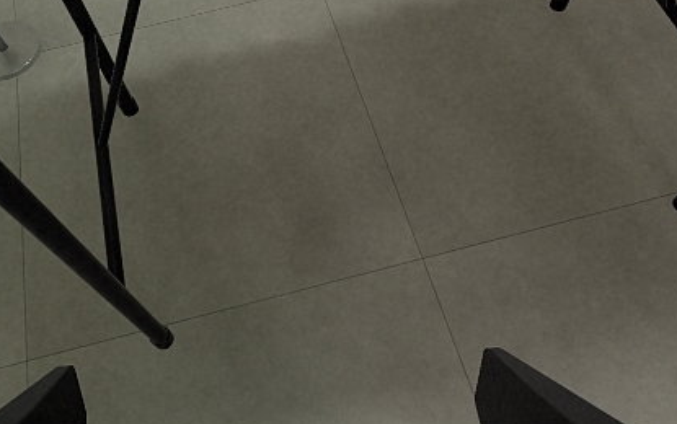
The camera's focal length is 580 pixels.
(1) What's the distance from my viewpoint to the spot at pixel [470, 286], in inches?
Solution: Approx. 34.0 inches
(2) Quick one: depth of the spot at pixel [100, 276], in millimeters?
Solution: Approx. 583 millimeters
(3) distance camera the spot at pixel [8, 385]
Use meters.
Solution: Approx. 0.797 meters
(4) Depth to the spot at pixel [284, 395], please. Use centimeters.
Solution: Approx. 79.1 centimeters
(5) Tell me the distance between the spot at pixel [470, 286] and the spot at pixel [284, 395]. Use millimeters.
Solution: Approx. 310 millimeters
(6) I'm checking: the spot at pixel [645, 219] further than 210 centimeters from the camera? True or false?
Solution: False
